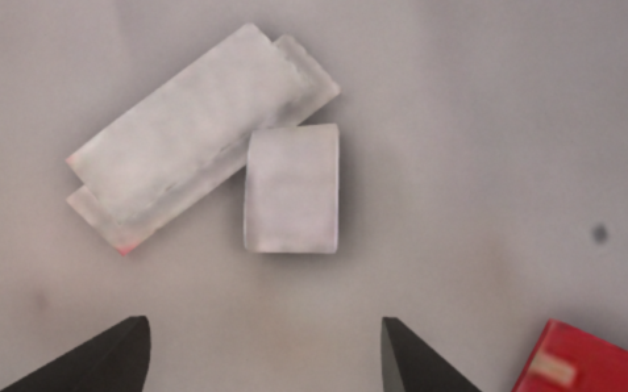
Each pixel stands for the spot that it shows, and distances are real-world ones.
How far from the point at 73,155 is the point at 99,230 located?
0.53 inches

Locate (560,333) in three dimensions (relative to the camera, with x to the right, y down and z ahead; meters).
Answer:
(0.041, 0.023, 0.121)

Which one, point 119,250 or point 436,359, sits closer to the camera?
point 436,359

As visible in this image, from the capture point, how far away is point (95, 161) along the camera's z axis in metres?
0.124

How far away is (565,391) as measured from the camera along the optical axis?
11.8 cm

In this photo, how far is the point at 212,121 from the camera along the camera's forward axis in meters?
0.123

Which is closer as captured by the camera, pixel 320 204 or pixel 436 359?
pixel 436 359

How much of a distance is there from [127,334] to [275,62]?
5.8 cm

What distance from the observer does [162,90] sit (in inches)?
4.87

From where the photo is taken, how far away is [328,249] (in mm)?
120

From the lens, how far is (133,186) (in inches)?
4.86

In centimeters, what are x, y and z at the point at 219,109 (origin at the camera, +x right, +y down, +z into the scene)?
(-1.6, -1.5, 12.4)

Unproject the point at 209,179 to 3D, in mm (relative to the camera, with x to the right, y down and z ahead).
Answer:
(-18, -3, 125)

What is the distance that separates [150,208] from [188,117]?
0.056ft

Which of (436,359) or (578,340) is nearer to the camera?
(436,359)

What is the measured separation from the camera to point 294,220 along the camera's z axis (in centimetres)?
11.7

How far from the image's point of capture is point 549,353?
0.396ft

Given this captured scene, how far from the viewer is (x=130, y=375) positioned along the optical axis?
8.4 cm

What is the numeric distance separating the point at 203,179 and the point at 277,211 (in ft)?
0.053
